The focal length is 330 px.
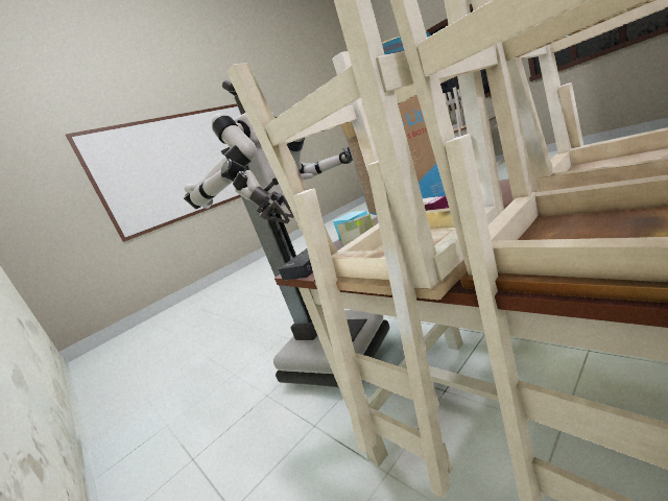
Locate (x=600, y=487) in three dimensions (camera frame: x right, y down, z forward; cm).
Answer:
(40.8, 36.3, 51.0)

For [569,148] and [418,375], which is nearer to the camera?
[418,375]

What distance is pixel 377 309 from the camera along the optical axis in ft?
2.635

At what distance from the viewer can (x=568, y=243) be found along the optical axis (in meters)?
0.458

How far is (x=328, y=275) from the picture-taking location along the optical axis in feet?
2.390

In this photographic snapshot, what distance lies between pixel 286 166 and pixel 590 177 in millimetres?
676

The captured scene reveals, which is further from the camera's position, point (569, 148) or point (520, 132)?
point (569, 148)

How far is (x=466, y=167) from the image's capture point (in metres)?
0.482

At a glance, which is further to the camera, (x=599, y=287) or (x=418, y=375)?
(x=418, y=375)

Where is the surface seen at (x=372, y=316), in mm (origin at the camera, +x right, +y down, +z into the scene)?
(202, 351, 1765)

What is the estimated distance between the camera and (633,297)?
405 millimetres

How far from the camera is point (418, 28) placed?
1.543 ft

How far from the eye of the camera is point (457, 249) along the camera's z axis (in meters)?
0.609

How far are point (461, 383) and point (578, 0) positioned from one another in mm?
1140

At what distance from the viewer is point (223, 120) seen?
1.322m

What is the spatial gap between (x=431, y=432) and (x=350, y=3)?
0.710 m

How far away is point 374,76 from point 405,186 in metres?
0.161

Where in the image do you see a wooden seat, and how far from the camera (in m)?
(592, 240), 0.444 m
